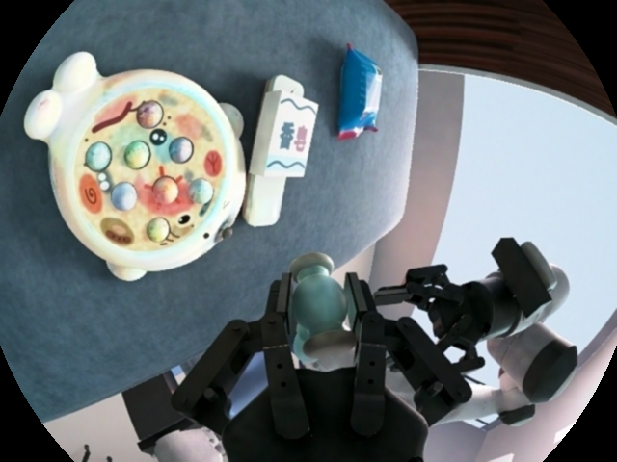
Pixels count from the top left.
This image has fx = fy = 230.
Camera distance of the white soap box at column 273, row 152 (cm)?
Its depth is about 23.3cm.
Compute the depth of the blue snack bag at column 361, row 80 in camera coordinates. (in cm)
Somewhere near 30.9cm.
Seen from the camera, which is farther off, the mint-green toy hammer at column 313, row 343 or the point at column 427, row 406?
The mint-green toy hammer at column 313, row 343 is further.
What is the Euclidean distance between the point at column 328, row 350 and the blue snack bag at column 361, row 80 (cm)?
It comes to 37.8cm.
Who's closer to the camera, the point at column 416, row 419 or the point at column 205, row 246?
Should be the point at column 416, row 419.
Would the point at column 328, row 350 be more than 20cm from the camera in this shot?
no
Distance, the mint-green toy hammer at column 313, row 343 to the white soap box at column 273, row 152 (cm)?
That's roughly 19.3cm.
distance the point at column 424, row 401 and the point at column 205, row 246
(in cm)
They're about 24.2cm apart.
